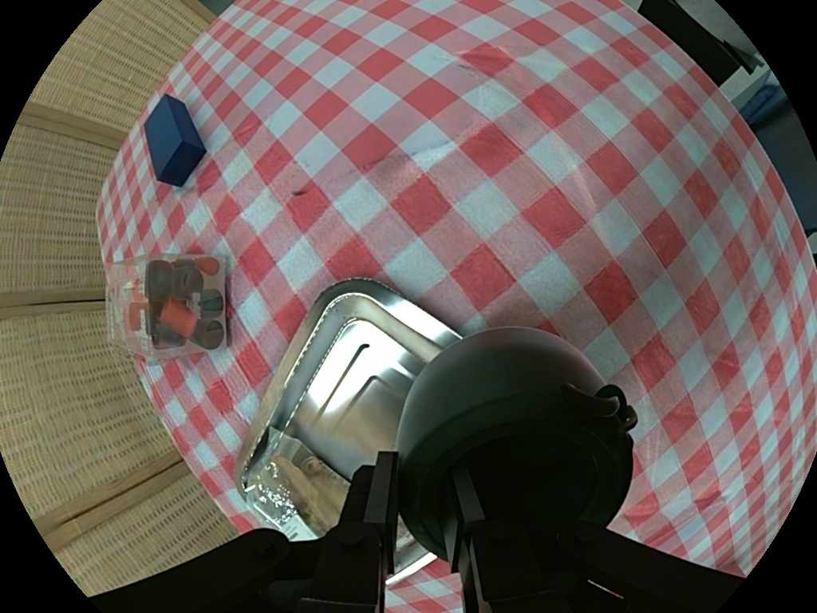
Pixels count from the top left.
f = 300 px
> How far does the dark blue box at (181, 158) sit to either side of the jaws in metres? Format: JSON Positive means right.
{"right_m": -0.226}
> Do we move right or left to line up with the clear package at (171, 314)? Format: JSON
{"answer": "left"}
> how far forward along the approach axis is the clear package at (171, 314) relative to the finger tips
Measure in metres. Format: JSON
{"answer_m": 0.085}
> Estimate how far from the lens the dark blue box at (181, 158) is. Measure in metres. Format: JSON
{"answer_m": 0.208}
